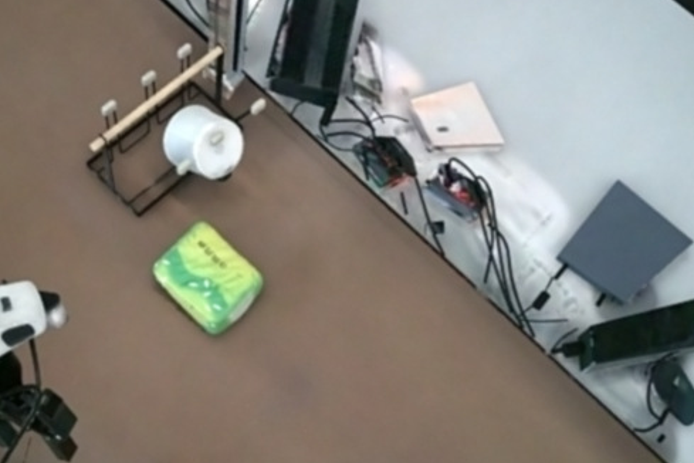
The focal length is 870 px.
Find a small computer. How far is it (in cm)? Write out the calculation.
Position in the image: (630, 226)
Opposite edges: (586, 218), (657, 275)
Apparent span = sqrt((657 - 586)^2 + (275 - 218)^2) = 91 px
Actual span: about 14.0 cm
Depth = focal length * actual span / apparent span = 870 * 14.0 / 91 = 133.8 cm
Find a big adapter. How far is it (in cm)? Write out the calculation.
Position in the image: (599, 348)
Opposite edges: (631, 315), (643, 361)
Apparent span = sqrt((643 - 631)^2 + (361 - 315)^2) = 48 px
Actual span: about 7.2 cm
Depth = focal length * actual span / apparent span = 870 * 7.2 / 48 = 130.5 cm
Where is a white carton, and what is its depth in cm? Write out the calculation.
Position in the image: (471, 122)
Opposite edges: (422, 140), (488, 109)
Apparent span = sqrt((488 - 422)^2 + (140 - 109)^2) = 73 px
Actual span: about 12.9 cm
Depth = focal length * actual span / apparent span = 870 * 12.9 / 73 = 153.7 cm
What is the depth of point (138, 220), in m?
1.34
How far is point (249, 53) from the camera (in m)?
1.50
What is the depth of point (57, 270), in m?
1.29
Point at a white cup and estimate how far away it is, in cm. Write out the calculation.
Position in the image: (200, 122)
Opposite edges: (167, 125), (238, 160)
Apparent span = sqrt((238 - 167)^2 + (160 - 125)^2) = 79 px
Actual span: about 11.3 cm
Depth = focal length * actual span / apparent span = 870 * 11.3 / 79 = 124.4 cm
